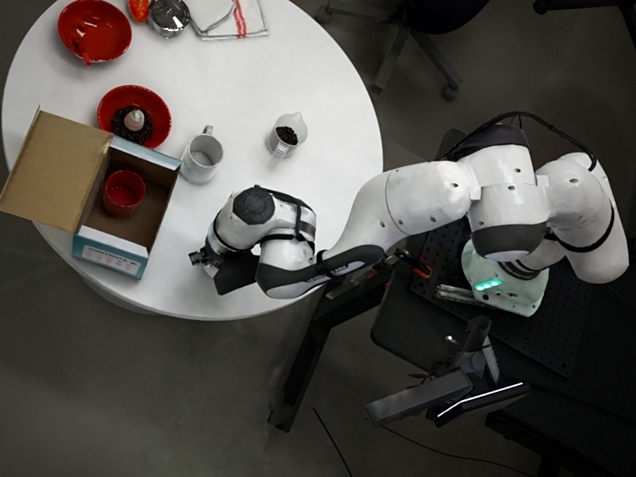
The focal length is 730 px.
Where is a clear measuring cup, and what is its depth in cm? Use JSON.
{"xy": [273, 140], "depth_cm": 173.7}
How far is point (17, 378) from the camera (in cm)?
210.1
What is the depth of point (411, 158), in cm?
284.9
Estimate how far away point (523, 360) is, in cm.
170.6
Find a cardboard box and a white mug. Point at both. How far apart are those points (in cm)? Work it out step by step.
Cardboard box: at (64, 169), depth ≈ 143.0 cm
White mug: at (202, 166), depth ≈ 160.3 cm
Gap across the image ≈ 24.2 cm
Depth gap = 160.3 − 143.0 = 17.3 cm
Total distance = √(gap across the image² + depth gap²) = √(24.2² + 17.3²) = 29.7 cm
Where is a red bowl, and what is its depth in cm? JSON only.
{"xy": [161, 126], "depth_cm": 167.4}
